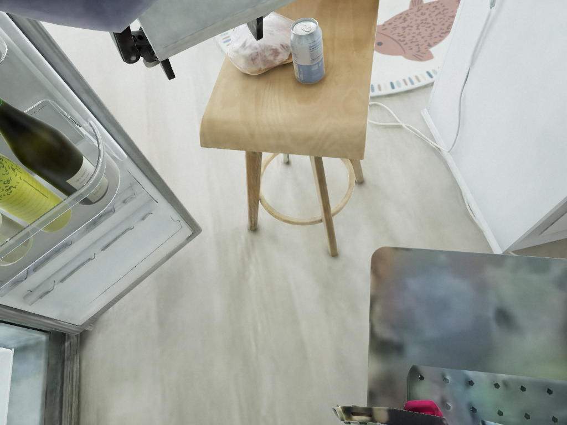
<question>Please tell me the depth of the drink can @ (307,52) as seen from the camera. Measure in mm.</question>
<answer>748</answer>
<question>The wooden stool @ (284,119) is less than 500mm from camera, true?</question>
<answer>No.</answer>
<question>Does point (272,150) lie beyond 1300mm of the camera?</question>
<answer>No.</answer>
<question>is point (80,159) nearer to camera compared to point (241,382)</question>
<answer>Yes.</answer>
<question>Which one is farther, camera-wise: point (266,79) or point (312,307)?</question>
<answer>point (312,307)</answer>
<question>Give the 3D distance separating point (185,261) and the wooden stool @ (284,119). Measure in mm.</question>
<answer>731</answer>
